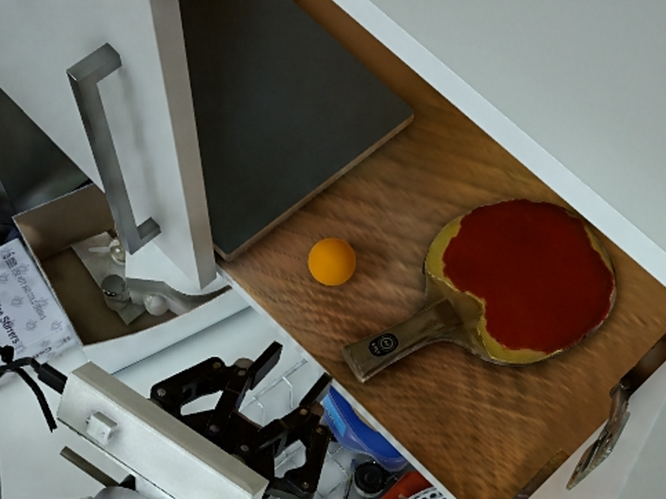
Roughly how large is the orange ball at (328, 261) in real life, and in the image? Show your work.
Real size ≈ 3.9 cm
Edges: (308, 261), (355, 261)
Apparent size = 355 - 308 = 47 px
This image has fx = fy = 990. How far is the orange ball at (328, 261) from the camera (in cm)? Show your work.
Depth = focal length · real size / apparent size = 990 · 3.9 / 47 = 82.1 cm
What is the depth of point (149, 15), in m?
0.533
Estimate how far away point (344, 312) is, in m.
0.838
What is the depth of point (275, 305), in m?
0.835
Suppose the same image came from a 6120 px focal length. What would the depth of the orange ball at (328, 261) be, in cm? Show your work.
Depth = focal length · real size / apparent size = 6120 · 3.9 / 47 = 507.8 cm
